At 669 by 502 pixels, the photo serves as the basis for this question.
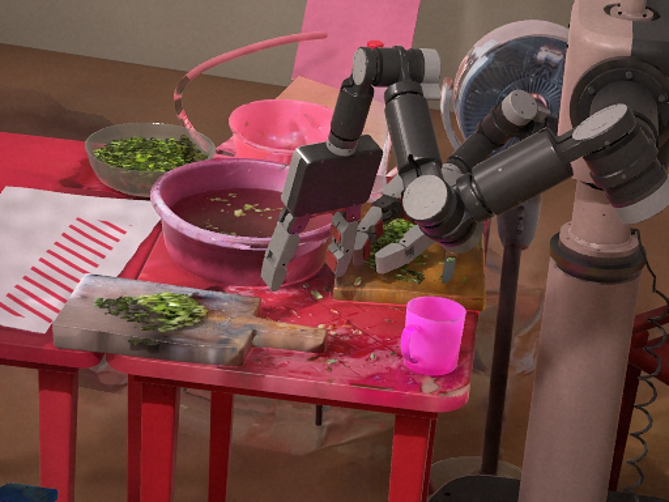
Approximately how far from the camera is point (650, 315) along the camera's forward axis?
3.93m

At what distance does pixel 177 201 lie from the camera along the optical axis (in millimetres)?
3401

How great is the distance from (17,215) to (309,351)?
690 mm

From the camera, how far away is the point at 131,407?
3.90m

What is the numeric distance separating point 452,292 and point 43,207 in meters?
0.78

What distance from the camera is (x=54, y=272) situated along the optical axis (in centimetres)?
324.0

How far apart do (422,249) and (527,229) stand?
24.16 inches

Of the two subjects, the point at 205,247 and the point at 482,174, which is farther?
the point at 205,247

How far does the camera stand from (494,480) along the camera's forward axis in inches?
146.69

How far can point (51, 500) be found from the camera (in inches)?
114.60

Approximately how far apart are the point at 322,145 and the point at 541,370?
2.137ft

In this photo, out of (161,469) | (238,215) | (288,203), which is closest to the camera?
(288,203)

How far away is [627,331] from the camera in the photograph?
3.26 m

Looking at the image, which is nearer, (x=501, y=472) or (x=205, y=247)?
(x=205, y=247)

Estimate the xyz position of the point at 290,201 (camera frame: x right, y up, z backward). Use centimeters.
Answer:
(-6.8, 7.6, -295.4)

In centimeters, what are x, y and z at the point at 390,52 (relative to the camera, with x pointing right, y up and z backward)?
(8.3, 29.4, -283.6)

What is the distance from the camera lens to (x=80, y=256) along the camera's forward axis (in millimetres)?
3301

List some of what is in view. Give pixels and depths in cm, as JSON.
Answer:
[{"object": "grey wooden cutting board", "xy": [225, 340], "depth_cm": 299.9}, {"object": "magenta plastic container", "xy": [437, 348], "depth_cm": 298.9}]
